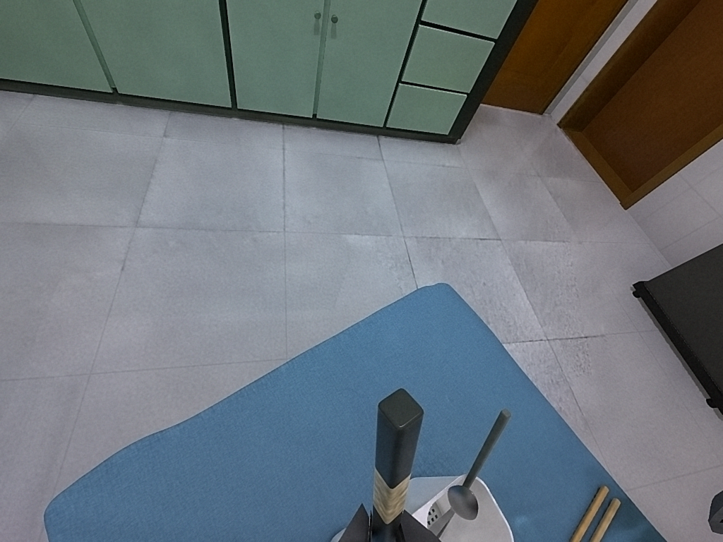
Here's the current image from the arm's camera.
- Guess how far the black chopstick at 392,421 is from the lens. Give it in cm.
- Maybe 5.0 centimetres.
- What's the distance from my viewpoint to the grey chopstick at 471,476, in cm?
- 28.5 centimetres from the camera.
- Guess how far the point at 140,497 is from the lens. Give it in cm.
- About 32.4 centimetres from the camera.
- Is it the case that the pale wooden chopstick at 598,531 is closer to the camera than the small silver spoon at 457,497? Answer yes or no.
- No
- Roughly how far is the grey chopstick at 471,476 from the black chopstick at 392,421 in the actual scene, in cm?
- Around 30.4 centimetres, point to point.
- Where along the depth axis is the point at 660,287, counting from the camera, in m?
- 1.375 metres.
